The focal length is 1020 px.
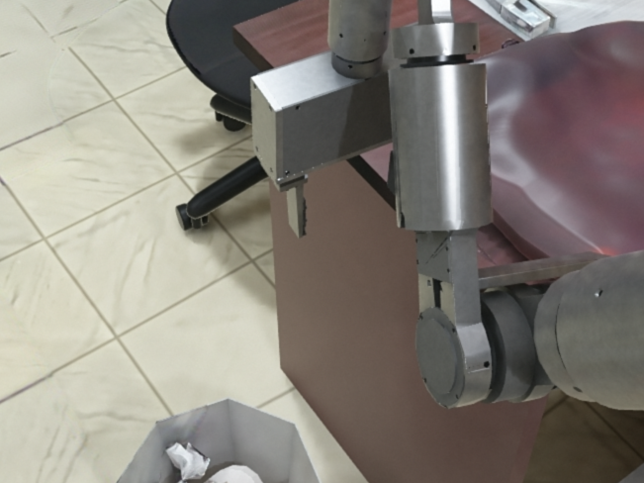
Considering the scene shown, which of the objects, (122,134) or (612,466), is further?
(122,134)

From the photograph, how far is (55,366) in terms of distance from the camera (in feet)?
6.02

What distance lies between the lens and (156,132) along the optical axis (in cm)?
224.0

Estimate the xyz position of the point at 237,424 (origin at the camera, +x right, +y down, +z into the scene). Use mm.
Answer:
(-121, 263, 1472)

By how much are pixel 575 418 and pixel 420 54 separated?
3.985 ft

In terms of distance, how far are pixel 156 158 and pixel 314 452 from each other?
2.577 ft

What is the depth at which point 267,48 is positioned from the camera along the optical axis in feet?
4.11

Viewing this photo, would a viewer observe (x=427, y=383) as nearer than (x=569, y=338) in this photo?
No

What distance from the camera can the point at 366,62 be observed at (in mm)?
774

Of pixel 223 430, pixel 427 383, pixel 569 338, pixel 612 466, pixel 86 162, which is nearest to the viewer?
pixel 569 338

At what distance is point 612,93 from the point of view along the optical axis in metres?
1.10

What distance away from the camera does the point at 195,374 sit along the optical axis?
1.82 metres

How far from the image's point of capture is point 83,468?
5.586ft

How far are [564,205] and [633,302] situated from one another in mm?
432

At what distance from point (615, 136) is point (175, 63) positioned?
152.2 centimetres

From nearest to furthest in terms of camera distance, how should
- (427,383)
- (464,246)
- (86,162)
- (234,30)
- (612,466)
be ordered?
(464,246) < (427,383) < (234,30) < (612,466) < (86,162)

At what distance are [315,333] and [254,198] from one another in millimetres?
585

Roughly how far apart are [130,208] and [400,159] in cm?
144.9

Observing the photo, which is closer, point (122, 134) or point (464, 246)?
point (464, 246)

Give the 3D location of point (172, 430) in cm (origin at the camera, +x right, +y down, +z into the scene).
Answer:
(-21.0, 26.5, 143.9)

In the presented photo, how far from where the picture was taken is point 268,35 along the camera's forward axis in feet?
4.17

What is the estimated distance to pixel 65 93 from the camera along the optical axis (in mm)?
2325

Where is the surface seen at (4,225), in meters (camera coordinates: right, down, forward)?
(-0.638, -0.033, 2.060)
